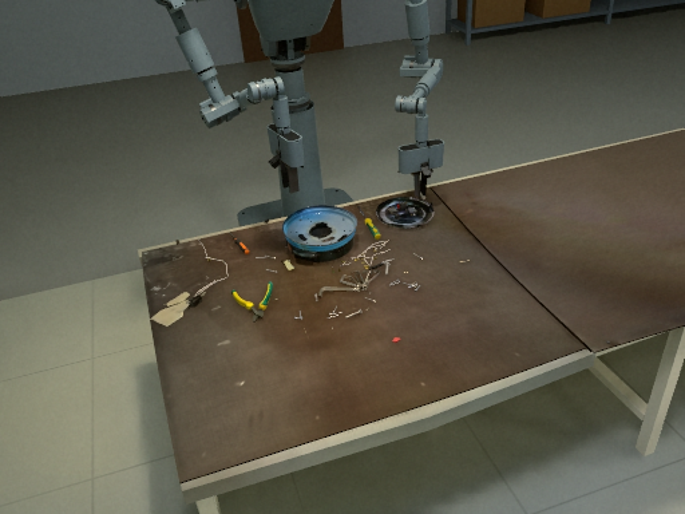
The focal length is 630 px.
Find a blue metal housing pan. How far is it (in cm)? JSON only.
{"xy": [317, 214], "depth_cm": 211.1}
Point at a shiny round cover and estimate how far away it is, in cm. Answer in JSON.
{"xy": [422, 214], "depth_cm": 216.2}
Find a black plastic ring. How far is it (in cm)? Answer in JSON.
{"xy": [295, 250], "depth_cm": 195.5}
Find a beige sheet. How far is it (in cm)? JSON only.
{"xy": [170, 316], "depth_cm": 177.4}
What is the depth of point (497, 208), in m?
2.173
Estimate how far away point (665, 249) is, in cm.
190.6
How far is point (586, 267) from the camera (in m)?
1.859
